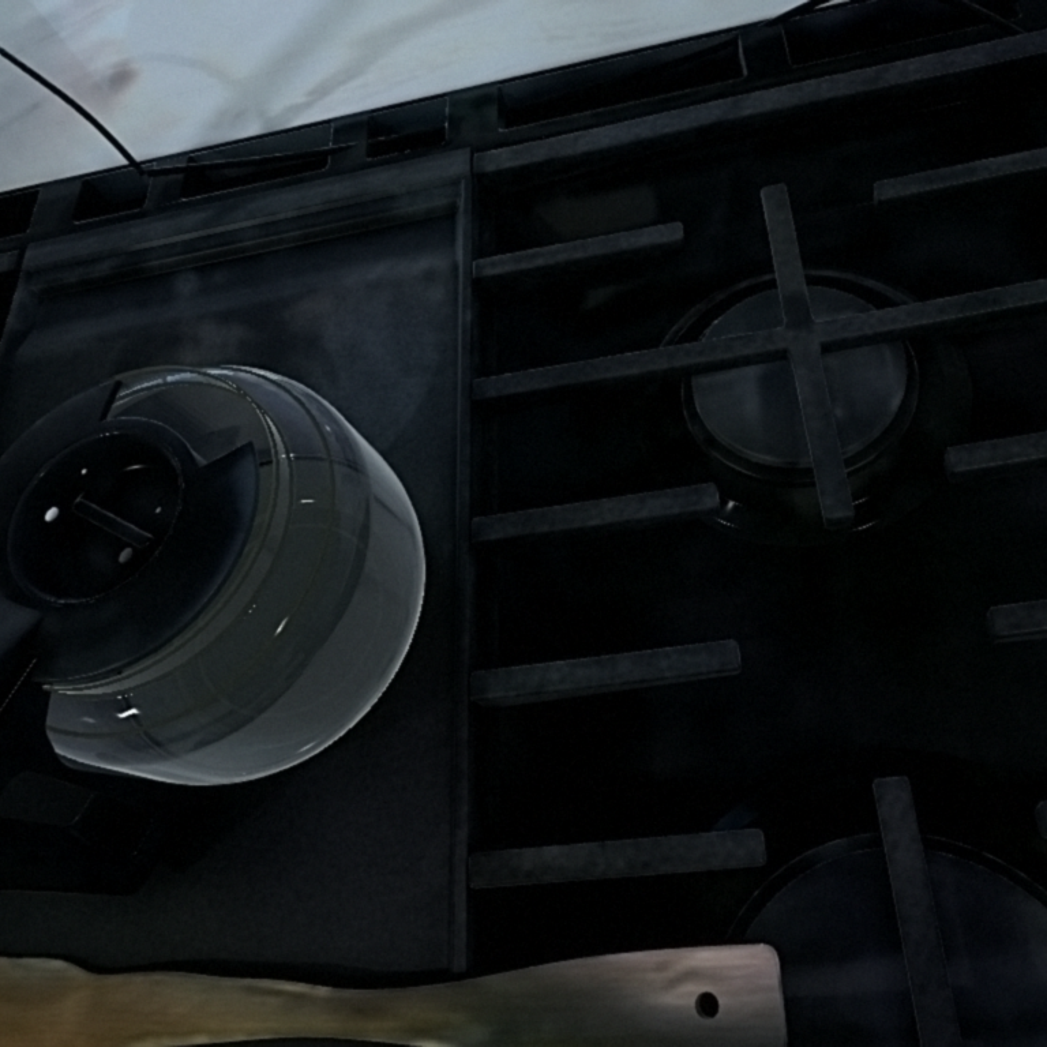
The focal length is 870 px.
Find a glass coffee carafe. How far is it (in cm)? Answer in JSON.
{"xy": [120, 642], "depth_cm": 21.3}
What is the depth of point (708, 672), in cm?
27.2
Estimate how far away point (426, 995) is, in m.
0.24
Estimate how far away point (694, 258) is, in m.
0.41
